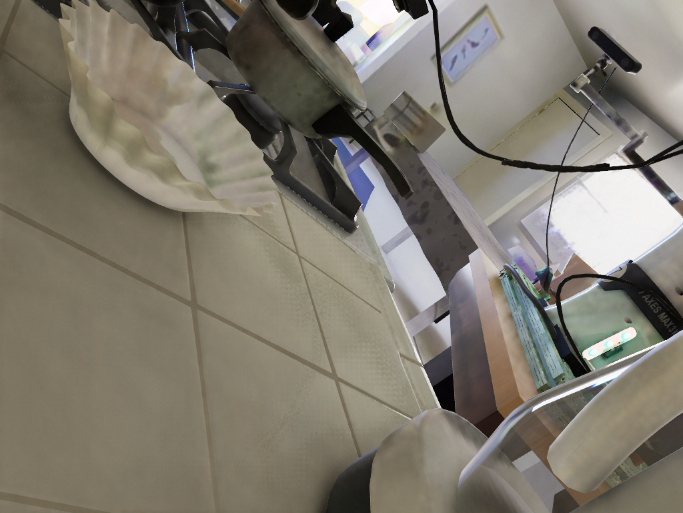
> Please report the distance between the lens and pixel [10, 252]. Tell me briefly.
Depth: 0.211m.
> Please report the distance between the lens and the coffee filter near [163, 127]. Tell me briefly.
Depth: 0.375m.
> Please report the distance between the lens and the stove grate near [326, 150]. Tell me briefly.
Depth: 0.684m.
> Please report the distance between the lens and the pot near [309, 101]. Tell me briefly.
Depth: 0.554m.
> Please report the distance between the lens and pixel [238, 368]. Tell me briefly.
Depth: 0.279m.
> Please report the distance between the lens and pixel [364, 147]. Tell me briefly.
Depth: 0.562m.
